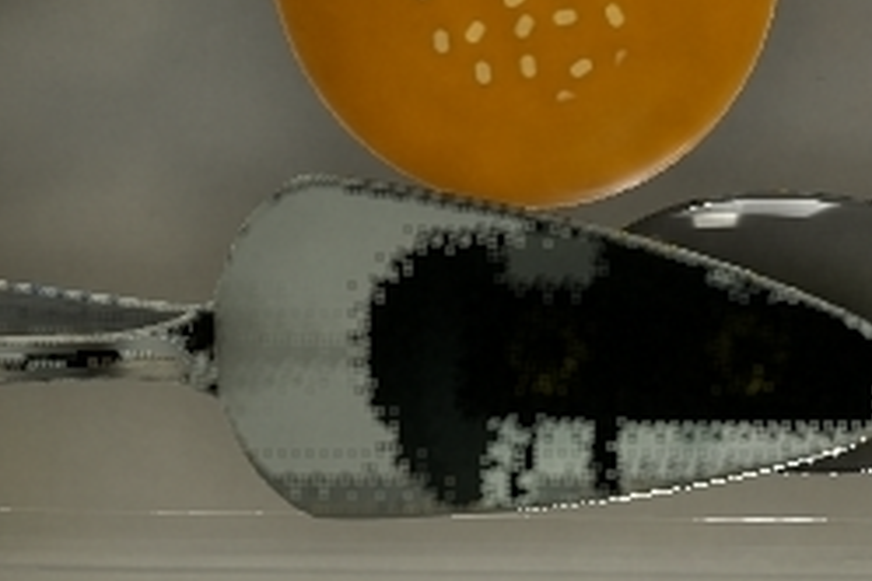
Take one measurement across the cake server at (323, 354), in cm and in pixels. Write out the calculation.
Real size: about 4.7 cm
Endpoints: (297, 510), (353, 178)
Apparent size = sqrt((353 - 297)^2 + (510 - 178)^2) = 337 px
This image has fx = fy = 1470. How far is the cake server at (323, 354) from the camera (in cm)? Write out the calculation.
Distance = focal length * real size / apparent size = 1470 * 4.7 / 337 = 20.5 cm
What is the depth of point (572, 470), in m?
0.201
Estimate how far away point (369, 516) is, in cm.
20.4
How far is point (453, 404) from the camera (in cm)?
19.8
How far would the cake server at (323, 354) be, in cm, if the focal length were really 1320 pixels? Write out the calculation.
Distance = focal length * real size / apparent size = 1320 * 4.7 / 337 = 18.4 cm
